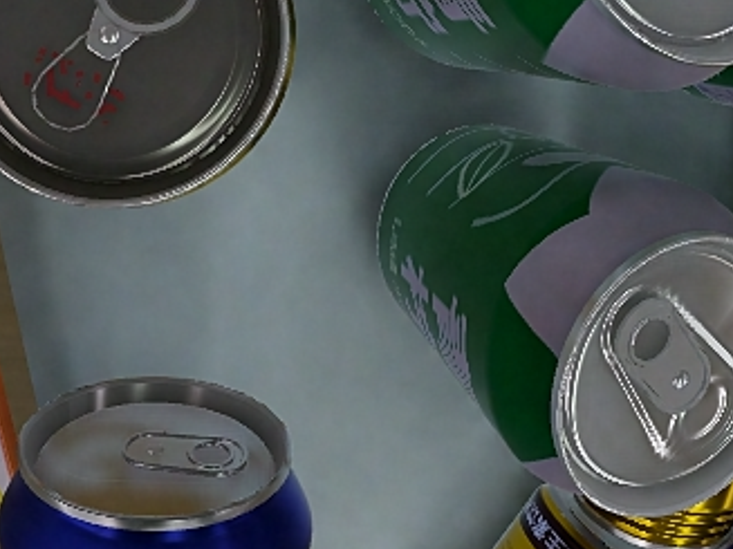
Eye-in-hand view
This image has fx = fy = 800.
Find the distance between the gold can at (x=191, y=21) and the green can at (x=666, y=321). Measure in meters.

About 0.094 meters

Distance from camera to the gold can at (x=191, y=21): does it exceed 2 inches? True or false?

True

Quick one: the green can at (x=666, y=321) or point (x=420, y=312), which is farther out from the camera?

Point (x=420, y=312)

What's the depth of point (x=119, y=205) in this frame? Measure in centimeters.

About 12.8 centimeters

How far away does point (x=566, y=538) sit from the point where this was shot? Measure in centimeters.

About 22.9 centimeters

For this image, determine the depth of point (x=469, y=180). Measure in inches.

About 7.1 inches

